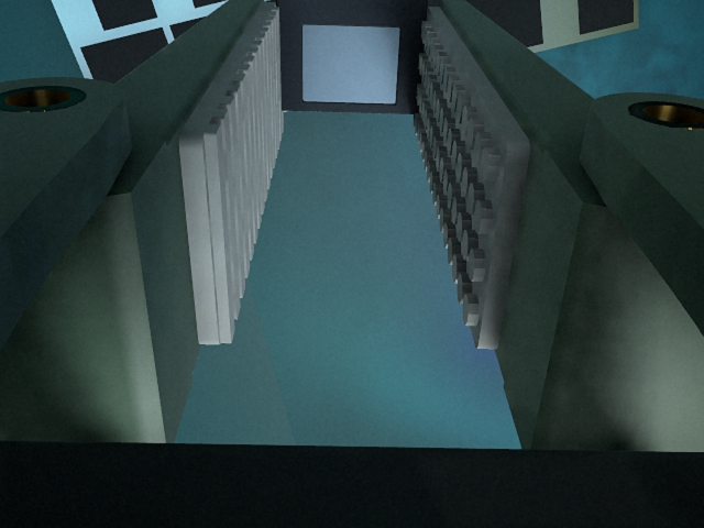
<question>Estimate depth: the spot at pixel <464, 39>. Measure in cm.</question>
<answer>9.1</answer>
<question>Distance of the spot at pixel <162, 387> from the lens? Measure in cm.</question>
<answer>5.3</answer>
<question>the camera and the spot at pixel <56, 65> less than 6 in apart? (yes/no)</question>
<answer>No.</answer>
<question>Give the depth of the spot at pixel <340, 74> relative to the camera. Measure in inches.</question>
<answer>4.6</answer>
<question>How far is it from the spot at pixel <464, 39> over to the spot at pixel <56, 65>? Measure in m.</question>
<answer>0.136</answer>
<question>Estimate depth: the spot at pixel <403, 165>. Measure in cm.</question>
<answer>20.6</answer>
